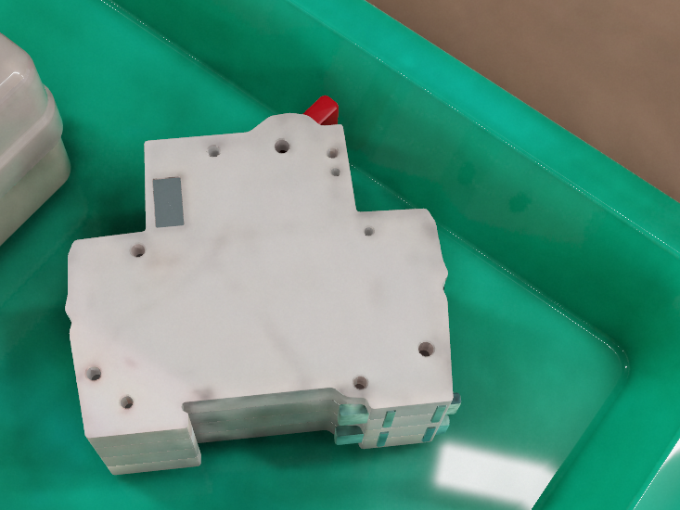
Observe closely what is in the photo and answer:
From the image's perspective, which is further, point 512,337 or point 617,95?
point 617,95

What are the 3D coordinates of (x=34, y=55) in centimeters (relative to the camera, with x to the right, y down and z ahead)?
(-8.0, -5.3, 29.0)

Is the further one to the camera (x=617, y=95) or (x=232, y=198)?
(x=617, y=95)

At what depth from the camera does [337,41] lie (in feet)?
0.86

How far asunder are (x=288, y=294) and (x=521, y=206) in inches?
2.50

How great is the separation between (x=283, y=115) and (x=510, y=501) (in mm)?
101

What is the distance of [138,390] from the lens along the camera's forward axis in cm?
21.9

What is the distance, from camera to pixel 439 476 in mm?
250

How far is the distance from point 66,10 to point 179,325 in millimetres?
114

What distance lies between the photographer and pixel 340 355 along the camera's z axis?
224 millimetres

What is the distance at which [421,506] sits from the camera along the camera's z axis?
247mm

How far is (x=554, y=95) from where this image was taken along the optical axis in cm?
29.5

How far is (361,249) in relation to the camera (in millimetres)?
234

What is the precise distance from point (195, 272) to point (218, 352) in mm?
19

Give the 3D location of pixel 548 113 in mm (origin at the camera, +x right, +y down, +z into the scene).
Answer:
(55, -37, 293)

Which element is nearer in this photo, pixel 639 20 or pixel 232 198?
pixel 232 198

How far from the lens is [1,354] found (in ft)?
0.84
